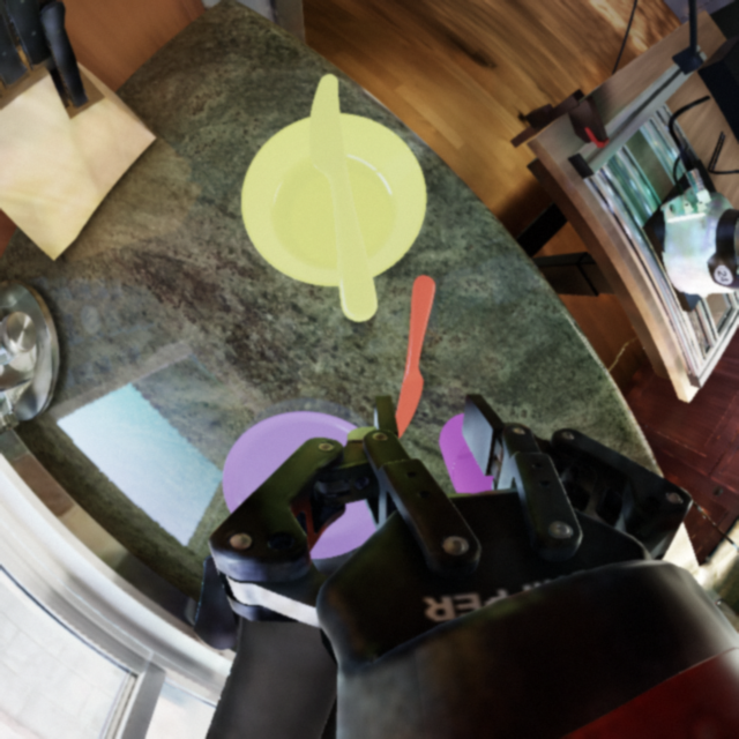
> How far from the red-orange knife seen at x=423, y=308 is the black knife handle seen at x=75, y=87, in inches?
14.9 inches
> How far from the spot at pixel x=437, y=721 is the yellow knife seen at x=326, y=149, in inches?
10.1 inches
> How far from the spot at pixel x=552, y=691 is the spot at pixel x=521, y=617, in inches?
0.4 inches
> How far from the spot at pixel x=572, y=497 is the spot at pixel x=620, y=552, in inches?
2.2 inches
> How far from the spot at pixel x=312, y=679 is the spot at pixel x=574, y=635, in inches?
16.0 inches
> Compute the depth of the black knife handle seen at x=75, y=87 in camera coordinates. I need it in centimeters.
16.1 centimeters
